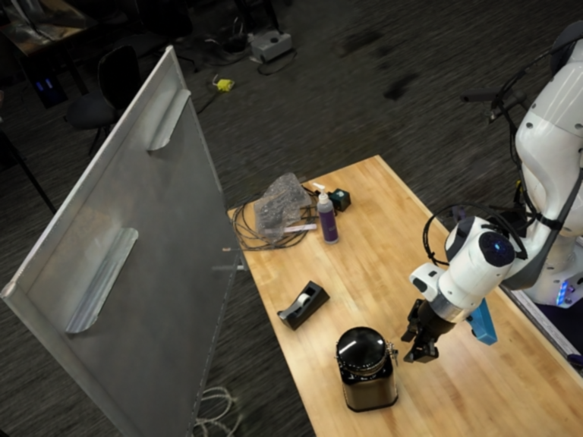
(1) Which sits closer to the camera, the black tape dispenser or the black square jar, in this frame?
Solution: The black square jar
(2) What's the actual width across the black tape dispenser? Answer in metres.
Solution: ~0.06 metres
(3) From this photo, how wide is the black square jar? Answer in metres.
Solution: ~0.13 metres
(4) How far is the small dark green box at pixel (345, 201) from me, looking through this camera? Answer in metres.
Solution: ~1.67 metres
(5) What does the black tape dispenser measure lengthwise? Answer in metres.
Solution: ~0.14 metres
